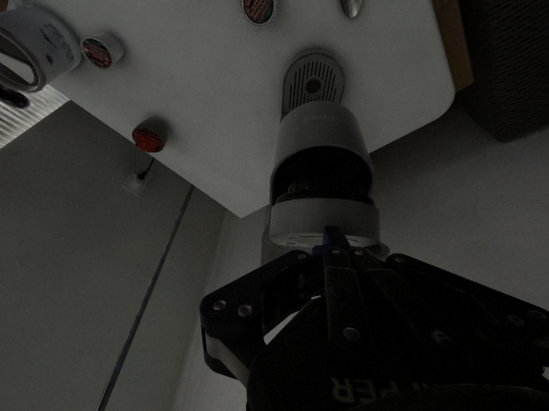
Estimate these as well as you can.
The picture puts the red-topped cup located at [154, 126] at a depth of 48.3 cm.
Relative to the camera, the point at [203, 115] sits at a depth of 50.0 cm.
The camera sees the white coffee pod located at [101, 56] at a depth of 38.8 cm.
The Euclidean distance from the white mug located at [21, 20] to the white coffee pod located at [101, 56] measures 9.5 cm.
